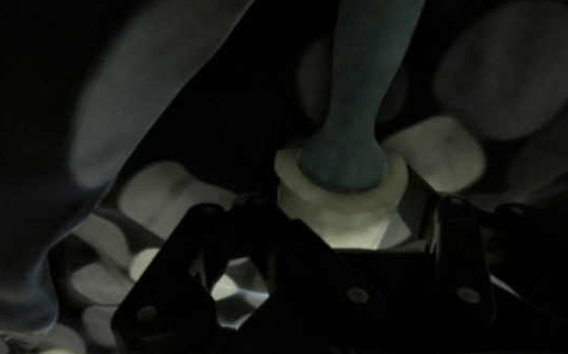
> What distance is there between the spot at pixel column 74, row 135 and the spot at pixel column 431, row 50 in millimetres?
Around 120 mm.
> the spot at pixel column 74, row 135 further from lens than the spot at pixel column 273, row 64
No.
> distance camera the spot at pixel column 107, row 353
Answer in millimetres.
Around 300 mm.
